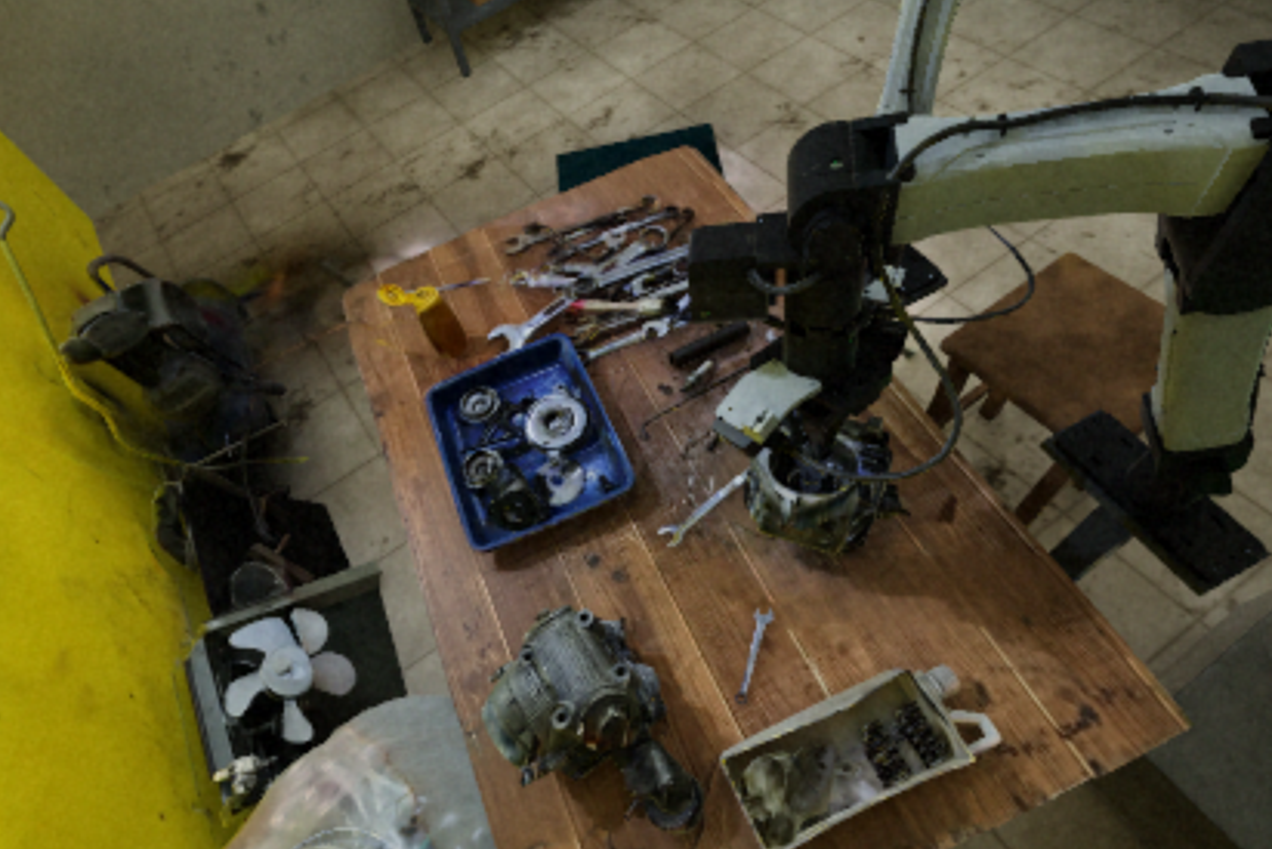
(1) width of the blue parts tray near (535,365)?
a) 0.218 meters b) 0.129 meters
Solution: a
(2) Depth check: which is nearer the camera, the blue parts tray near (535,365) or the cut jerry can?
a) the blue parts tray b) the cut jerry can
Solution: b
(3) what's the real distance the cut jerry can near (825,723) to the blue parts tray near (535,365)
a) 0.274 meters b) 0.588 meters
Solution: b
